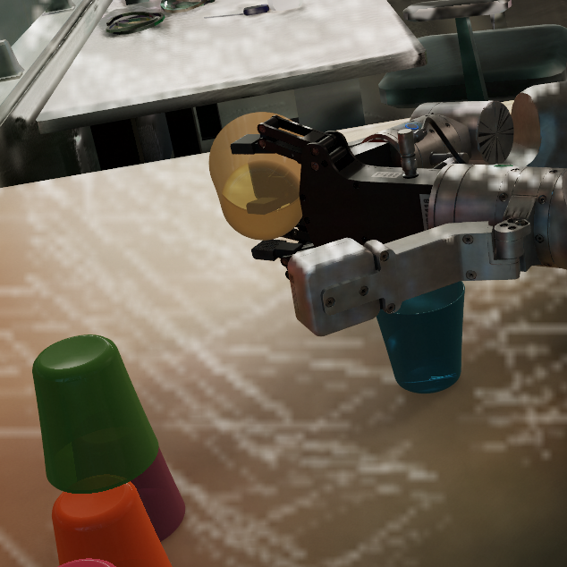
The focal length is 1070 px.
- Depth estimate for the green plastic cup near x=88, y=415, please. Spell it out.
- Twenty-seven inches
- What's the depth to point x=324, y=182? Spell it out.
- Twenty-seven inches
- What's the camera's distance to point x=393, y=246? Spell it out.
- Twenty-three inches
